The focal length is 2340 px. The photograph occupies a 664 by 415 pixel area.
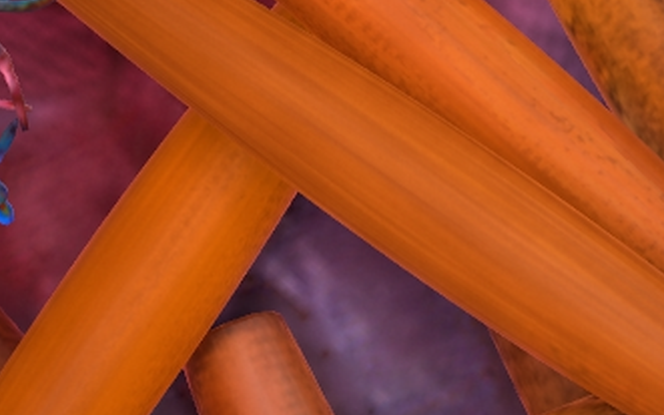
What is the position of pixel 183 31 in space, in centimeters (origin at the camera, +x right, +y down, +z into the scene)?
(-2.9, -3.5, 46.0)

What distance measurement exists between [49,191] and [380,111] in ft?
0.325

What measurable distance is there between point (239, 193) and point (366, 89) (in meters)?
0.039

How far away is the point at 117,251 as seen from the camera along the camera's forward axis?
0.463 metres

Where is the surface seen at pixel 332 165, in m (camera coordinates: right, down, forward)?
(0.000, -0.008, 0.444)

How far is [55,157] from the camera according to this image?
0.515 metres

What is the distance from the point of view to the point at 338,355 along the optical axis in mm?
496

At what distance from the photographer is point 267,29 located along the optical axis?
457mm

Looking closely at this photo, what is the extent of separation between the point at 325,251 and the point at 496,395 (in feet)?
0.158

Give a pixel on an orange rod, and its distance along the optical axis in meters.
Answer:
(618, 319), 0.422 meters

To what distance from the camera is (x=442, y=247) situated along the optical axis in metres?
0.435

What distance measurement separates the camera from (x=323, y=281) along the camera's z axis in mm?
500

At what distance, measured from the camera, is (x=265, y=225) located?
477 mm

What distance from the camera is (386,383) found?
0.494 m

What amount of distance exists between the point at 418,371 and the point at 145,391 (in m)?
0.064
